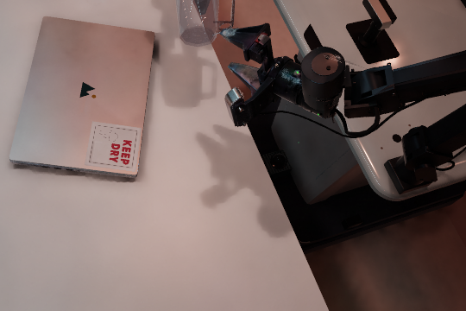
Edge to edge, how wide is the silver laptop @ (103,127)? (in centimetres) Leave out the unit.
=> 22.5
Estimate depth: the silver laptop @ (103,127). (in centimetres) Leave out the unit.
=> 104.7
